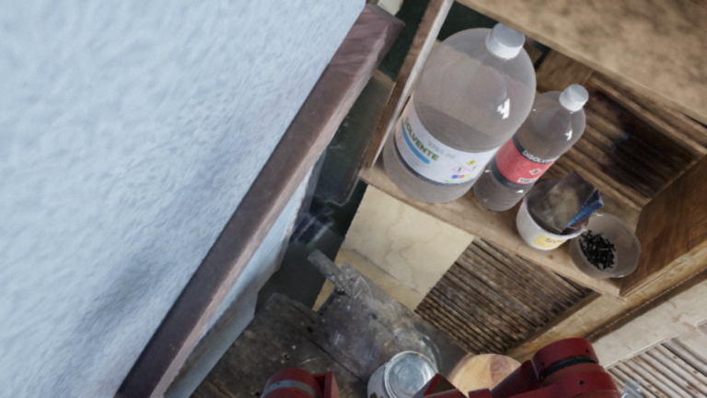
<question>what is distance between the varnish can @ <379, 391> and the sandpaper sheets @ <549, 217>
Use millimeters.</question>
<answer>about 439 mm</answer>
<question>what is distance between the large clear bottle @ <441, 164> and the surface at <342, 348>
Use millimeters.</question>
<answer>about 520 mm</answer>
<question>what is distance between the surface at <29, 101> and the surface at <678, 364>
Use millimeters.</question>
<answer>about 1349 mm</answer>
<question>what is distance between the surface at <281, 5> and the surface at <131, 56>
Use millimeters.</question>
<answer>about 187 mm</answer>
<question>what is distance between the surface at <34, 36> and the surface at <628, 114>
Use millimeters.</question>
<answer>about 916 mm</answer>
